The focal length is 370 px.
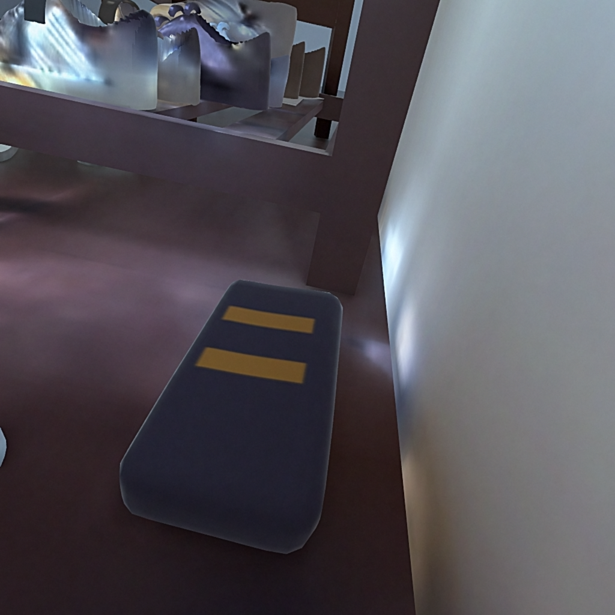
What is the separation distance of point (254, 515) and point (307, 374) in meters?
0.07

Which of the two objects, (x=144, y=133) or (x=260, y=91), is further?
(x=260, y=91)

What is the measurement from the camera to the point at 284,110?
565 millimetres

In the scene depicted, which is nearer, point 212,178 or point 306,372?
point 306,372

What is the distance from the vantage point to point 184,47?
1.334ft

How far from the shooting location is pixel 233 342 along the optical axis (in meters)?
0.21

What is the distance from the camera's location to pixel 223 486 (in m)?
0.15

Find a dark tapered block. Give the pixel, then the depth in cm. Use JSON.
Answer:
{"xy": [246, 421], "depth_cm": 17.0}

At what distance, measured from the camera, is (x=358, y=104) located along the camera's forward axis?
272mm

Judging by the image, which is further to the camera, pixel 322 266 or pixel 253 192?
pixel 322 266

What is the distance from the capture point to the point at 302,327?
234 mm

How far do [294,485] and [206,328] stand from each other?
112mm

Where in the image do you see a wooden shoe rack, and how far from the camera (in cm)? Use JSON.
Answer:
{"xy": [262, 143], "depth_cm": 29.5}

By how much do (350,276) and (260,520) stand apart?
0.24 metres

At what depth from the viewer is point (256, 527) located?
0.478 ft

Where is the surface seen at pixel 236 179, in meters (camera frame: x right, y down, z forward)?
(-0.059, -0.108, 0.313)

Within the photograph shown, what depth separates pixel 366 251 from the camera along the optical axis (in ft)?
1.09

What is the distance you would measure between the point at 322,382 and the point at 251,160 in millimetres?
199

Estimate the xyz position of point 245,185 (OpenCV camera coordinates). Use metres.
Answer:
(-0.052, -0.103, 0.315)
